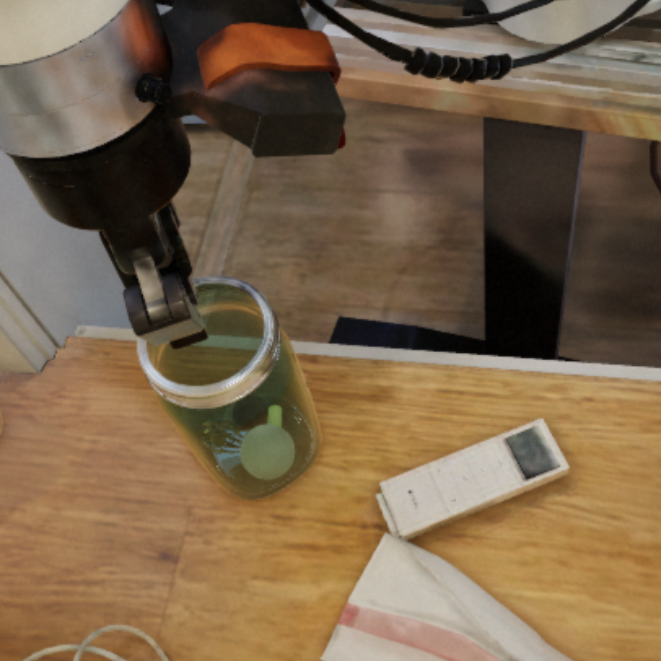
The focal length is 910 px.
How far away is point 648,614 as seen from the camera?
0.588 m

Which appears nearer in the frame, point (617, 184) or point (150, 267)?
point (150, 267)

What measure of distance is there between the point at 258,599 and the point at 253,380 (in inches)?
7.17

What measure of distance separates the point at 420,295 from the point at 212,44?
128.1 cm

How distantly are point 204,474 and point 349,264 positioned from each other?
40.79 inches

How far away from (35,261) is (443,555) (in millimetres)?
386

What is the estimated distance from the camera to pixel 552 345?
123.9 cm

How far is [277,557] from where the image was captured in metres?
0.646

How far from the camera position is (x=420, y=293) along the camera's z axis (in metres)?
1.633

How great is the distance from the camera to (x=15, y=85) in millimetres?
324

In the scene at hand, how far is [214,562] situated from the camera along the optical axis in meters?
0.651

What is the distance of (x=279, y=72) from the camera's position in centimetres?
36.3

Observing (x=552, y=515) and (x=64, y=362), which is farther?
(x=64, y=362)

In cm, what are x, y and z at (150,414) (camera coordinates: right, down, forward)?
(-14.3, 6.7, 72.4)

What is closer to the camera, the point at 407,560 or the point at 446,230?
the point at 407,560

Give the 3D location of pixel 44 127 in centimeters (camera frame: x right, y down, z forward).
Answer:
(-10.6, -7.5, 34.1)

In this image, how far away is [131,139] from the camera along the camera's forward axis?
36.8cm

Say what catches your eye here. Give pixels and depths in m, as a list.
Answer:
- green glass (274, 417): 0.580 m
- white remote control (438, 489): 0.639 m
